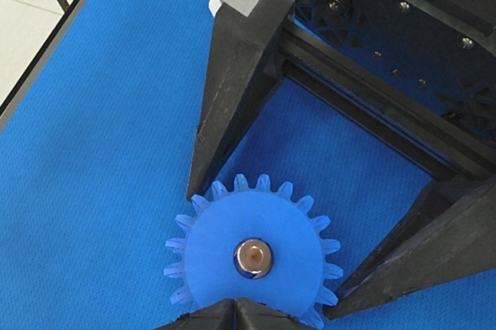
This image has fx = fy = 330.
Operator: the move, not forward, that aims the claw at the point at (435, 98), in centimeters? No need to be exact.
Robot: Right by 9 cm, up by 7 cm.
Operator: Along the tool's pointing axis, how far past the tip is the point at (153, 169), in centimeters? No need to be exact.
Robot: 8 cm.
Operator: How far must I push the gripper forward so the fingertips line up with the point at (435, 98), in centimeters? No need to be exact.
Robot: 5 cm.
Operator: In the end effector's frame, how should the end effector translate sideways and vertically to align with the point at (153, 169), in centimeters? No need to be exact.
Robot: Left by 4 cm, up by 3 cm.
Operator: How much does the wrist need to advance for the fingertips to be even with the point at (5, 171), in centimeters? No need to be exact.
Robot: 7 cm.
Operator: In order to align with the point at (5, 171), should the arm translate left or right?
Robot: Left.
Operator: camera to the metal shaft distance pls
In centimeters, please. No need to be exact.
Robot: 12 cm.
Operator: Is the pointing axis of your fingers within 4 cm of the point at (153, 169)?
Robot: No.
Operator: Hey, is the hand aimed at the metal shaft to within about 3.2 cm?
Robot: Yes.
